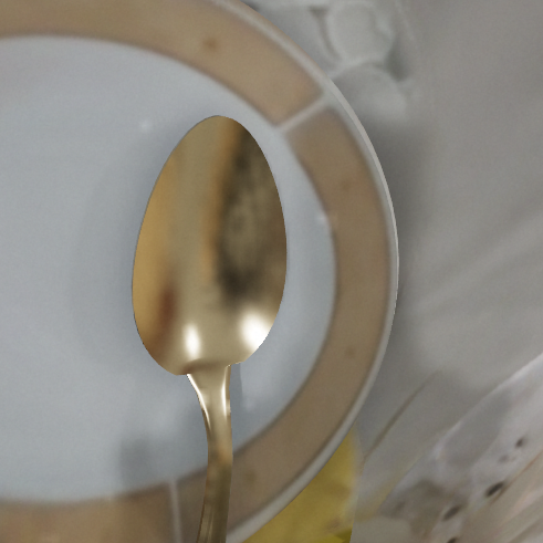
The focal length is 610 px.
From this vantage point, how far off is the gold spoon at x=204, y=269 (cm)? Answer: 13.3 centimeters
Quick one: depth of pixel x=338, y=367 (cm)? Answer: 15.0 centimeters
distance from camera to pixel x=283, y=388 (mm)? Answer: 152 millimeters
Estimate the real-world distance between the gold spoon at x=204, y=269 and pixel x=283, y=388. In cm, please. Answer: 4.0 centimeters
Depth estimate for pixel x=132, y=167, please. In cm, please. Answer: 12.1 centimeters
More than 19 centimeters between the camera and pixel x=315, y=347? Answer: no
